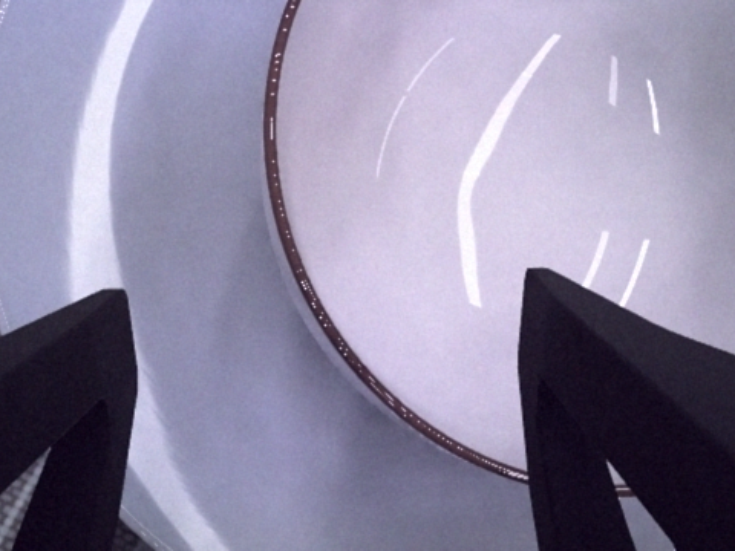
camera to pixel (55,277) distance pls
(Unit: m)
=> ~0.215 m.
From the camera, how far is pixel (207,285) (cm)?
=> ~22.6 cm.
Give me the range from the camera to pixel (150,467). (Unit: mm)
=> ~213 mm.
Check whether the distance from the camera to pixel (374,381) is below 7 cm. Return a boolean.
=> False
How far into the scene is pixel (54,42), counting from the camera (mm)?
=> ~221 mm.
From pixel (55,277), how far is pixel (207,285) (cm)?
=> ~3.0 cm.
